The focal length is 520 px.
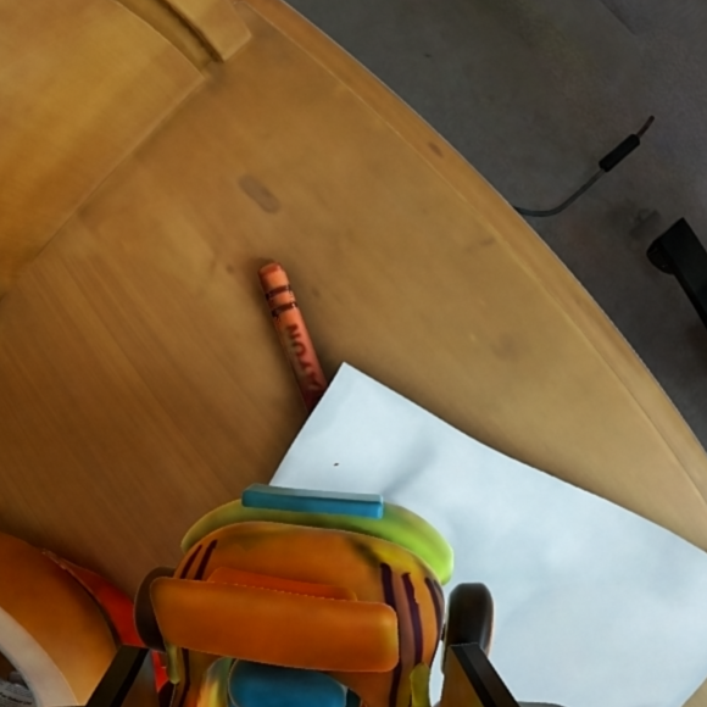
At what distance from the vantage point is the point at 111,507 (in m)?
0.201

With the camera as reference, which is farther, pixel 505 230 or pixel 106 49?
pixel 505 230

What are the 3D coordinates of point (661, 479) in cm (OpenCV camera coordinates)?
(11.8, 5.0, 17.4)

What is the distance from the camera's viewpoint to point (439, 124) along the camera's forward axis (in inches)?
35.06

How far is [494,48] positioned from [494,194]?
0.893 meters

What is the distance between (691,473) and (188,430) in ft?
0.657

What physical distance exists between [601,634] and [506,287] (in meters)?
0.144

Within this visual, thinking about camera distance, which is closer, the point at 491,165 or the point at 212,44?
the point at 212,44

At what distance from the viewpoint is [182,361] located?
0.642ft

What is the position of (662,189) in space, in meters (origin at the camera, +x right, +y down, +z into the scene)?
(0.594, -0.290, 0.841)

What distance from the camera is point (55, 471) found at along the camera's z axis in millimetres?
205

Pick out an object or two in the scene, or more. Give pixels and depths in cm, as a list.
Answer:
- orange crayon (274, 283): 18.2 cm

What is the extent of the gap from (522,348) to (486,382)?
0.017m

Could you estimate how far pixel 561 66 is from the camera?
85.6 centimetres

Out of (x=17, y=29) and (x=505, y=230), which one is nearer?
(x=17, y=29)

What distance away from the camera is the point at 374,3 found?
89.6cm

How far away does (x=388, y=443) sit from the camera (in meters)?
0.174

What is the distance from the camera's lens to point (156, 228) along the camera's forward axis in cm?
19.6
